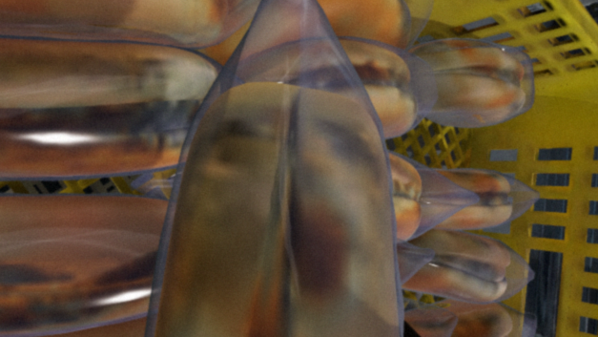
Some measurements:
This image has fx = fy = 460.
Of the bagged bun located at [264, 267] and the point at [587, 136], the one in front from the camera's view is the bagged bun located at [264, 267].
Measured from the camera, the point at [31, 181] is 34.3 centimeters away.
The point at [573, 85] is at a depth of 39.9 centimeters.
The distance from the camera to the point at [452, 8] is 31.0 centimeters.
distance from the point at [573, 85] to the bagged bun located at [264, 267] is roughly 43.1 centimeters
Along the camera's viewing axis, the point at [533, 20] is 31.0 centimeters out.
